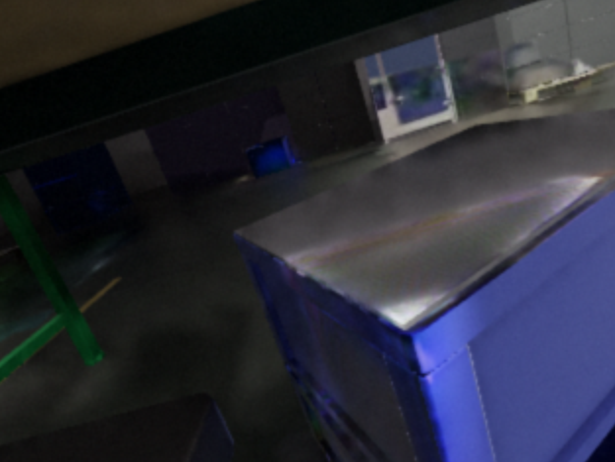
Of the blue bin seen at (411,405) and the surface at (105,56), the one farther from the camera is the surface at (105,56).
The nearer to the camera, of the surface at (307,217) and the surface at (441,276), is the surface at (441,276).
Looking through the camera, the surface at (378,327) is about 255 mm away.
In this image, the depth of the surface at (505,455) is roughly 305 mm.
